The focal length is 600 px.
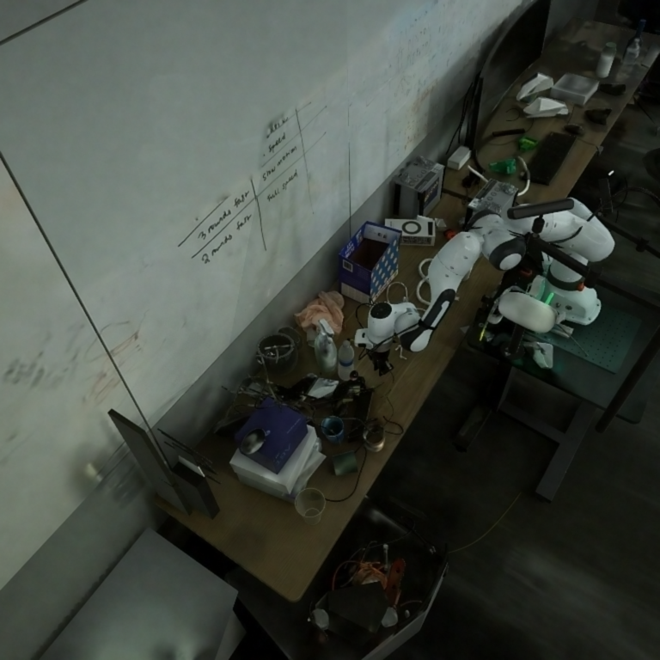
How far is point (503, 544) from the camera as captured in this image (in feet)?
8.222

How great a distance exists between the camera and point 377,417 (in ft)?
7.280

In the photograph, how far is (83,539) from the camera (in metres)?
1.901

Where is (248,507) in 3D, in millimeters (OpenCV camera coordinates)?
(-273, 596, 2021)

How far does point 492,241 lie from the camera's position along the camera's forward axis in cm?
180.6

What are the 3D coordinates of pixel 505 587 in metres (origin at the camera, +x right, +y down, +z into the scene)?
(0.701, 1.026, 2.400)

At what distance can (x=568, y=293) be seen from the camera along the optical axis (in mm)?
2104

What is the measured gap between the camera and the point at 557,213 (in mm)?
1837

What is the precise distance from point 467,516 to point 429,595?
0.662m

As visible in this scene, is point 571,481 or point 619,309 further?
point 571,481

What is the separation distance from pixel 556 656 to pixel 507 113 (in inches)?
106.65

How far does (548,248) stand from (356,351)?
0.986 meters

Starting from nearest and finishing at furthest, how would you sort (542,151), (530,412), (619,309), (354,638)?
(354,638), (619,309), (530,412), (542,151)

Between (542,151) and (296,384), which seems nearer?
(296,384)

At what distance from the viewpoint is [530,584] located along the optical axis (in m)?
2.403

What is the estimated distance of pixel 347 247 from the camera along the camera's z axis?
2481mm

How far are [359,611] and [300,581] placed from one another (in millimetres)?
204
